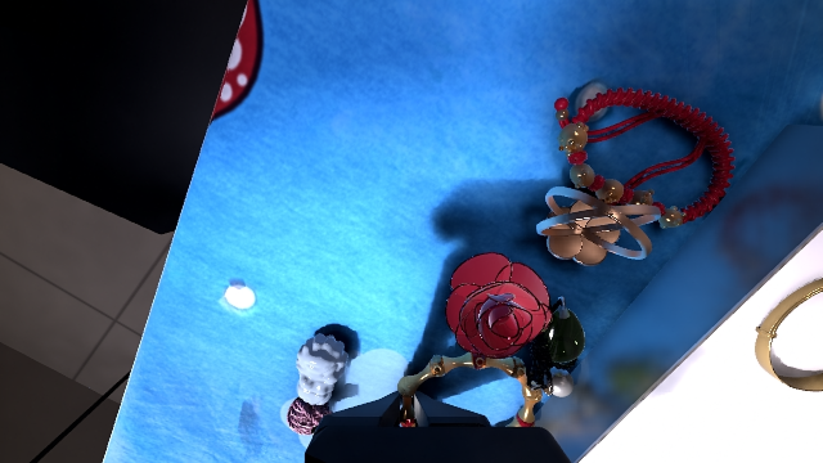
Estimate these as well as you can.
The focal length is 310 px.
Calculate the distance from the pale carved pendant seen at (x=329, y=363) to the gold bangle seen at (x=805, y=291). 214 millimetres
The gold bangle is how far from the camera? 136 millimetres.
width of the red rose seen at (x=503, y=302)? Just about 46 millimetres.
